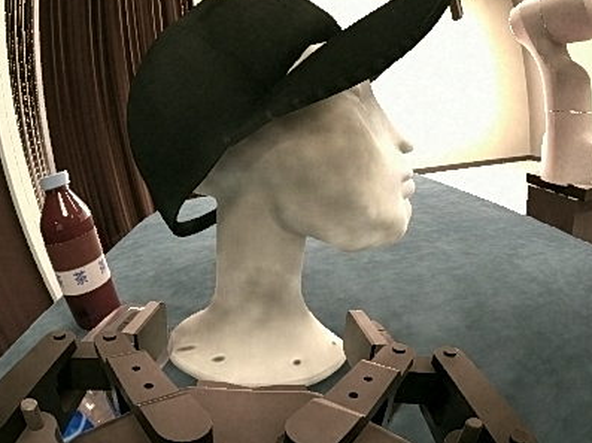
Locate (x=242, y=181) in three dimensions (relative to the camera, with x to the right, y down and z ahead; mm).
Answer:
(-30, -23, 178)

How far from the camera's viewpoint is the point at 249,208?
188 millimetres

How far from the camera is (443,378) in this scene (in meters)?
0.088

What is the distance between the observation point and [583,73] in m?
0.380

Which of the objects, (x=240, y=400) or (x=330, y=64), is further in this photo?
(x=330, y=64)

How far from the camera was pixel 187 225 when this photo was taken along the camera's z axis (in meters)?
0.243

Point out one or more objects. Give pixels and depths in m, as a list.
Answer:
- black cap (237, 52): 0.137 m

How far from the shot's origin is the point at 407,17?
102mm

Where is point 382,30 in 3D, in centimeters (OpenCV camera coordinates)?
(3.6, -7.6, 10.9)

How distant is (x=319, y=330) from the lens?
0.723 feet

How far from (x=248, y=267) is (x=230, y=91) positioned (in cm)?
10.9

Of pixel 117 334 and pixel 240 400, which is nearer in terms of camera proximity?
pixel 240 400

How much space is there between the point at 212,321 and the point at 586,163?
0.668 metres

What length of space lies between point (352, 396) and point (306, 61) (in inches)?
5.18

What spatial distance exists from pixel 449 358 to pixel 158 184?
0.158m

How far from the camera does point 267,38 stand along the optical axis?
0.439ft

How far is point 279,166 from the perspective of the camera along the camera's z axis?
16.0 cm

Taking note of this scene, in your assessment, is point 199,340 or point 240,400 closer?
point 240,400
